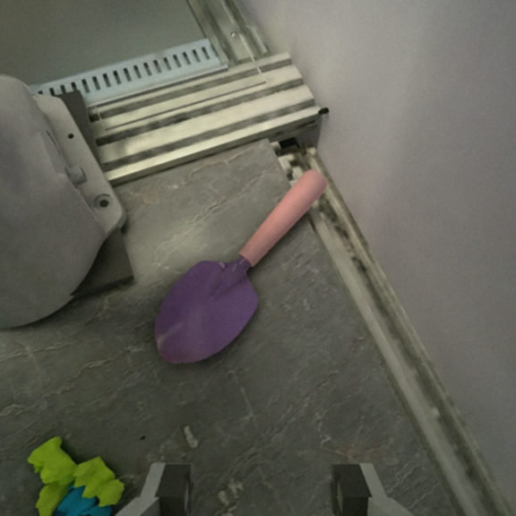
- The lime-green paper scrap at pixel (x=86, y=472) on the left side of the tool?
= yep
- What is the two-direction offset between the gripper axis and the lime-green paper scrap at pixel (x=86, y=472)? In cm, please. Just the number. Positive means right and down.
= [-11.8, 8.7]
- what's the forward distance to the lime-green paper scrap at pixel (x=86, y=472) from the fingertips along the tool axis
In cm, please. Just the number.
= 10.0
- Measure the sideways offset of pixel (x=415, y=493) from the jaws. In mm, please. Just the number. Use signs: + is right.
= 122
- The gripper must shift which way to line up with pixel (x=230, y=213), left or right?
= left
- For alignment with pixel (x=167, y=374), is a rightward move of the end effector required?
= nope
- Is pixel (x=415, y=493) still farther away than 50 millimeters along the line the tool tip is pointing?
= yep
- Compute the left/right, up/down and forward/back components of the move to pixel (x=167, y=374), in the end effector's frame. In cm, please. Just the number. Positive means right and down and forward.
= [-7.0, 4.2, 15.1]
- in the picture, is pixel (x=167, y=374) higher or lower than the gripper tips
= higher
